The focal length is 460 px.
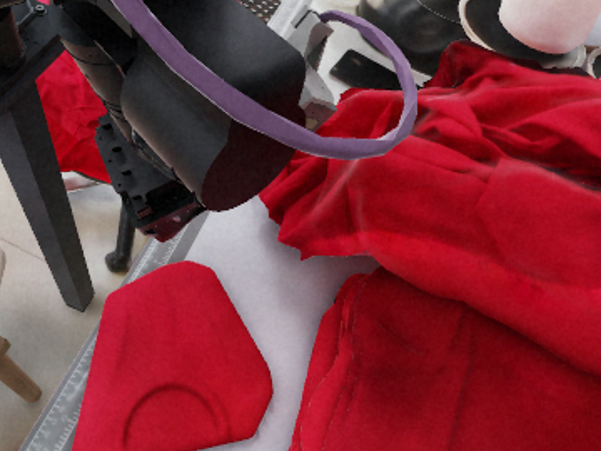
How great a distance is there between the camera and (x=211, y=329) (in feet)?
1.327

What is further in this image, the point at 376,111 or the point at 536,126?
the point at 376,111

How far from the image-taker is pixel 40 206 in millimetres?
673

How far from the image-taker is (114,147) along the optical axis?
11.21 inches

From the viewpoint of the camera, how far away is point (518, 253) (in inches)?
11.94

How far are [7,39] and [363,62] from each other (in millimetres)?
437

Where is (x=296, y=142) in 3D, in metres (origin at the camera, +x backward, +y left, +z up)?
(-0.142, 0.003, 0.025)

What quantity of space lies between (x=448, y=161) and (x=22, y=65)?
445 millimetres

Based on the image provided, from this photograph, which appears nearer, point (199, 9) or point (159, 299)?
point (199, 9)

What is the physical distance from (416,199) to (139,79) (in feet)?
0.692

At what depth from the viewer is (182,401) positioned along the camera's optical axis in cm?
36.9

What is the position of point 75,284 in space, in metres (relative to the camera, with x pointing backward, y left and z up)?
(-0.936, 0.496, -0.130)

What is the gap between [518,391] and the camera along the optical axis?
386 millimetres

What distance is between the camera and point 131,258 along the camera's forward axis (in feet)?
3.814

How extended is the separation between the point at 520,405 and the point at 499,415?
22 millimetres

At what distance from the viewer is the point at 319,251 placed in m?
0.439

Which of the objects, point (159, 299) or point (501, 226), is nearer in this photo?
point (501, 226)
